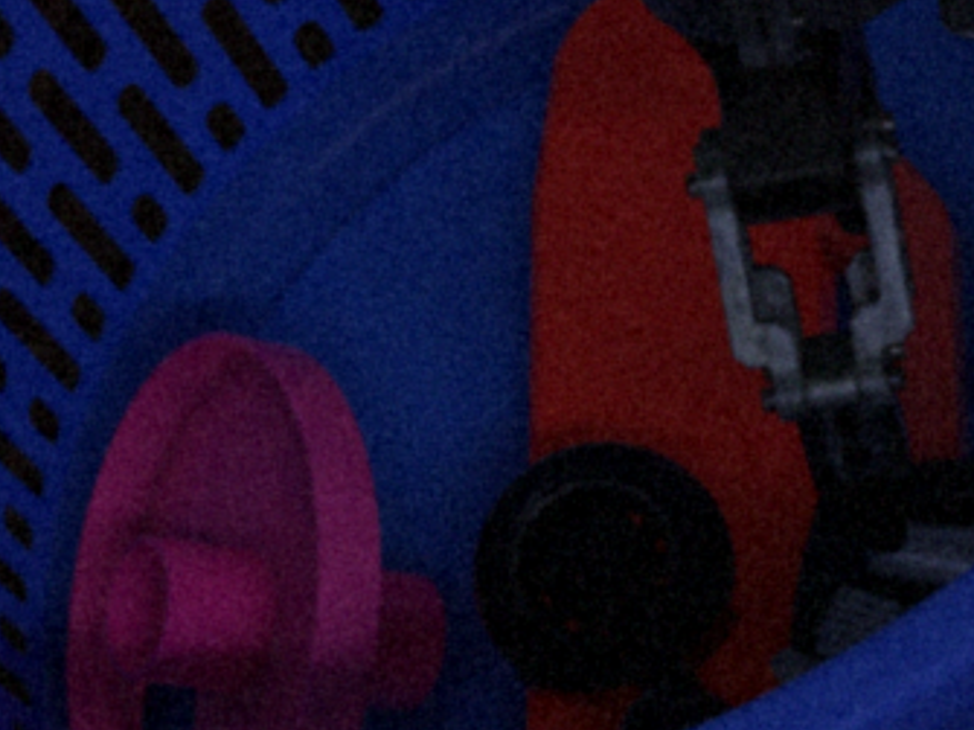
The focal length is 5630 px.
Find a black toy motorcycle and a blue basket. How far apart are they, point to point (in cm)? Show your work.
Black toy motorcycle: pixel (687, 618), depth: about 133.2 cm
Blue basket: pixel (364, 161), depth: about 151.4 cm
Difference in the image plane: about 13.3 cm
Depth difference = 151.4 - 133.2 = 18.2 cm
Distance = sqrt(difference in the image plane^2 + depth difference^2) = sqrt(13.3^2 + 18.2^2) = 22.5 cm
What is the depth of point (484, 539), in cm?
135.3
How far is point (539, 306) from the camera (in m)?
1.431
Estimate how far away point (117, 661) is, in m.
1.381
